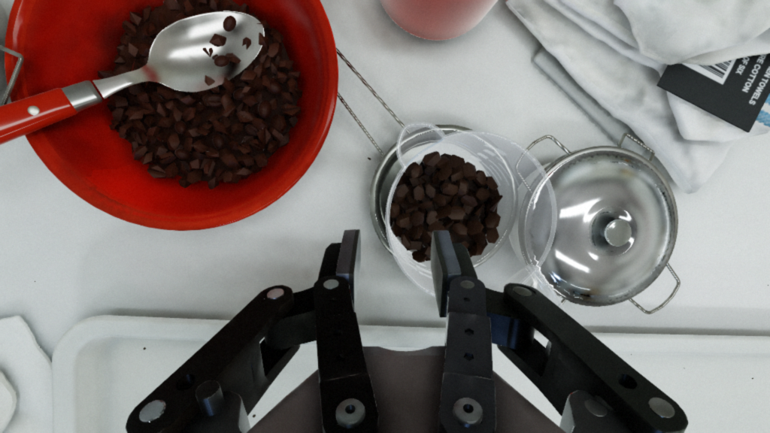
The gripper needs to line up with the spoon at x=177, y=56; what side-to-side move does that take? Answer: Left: 12.5 cm
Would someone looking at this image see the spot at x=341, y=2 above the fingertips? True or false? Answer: True
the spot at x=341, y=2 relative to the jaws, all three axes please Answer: Left: 3.4 cm, then up: 10.3 cm, then forward: 13.5 cm
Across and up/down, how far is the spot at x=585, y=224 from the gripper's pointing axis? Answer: Right: 11.0 cm, then down: 1.1 cm
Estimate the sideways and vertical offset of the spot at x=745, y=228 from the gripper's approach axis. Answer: Right: 26.2 cm, then down: 4.5 cm
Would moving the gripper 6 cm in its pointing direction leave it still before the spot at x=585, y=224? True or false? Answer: False
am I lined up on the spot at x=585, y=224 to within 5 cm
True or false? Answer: False
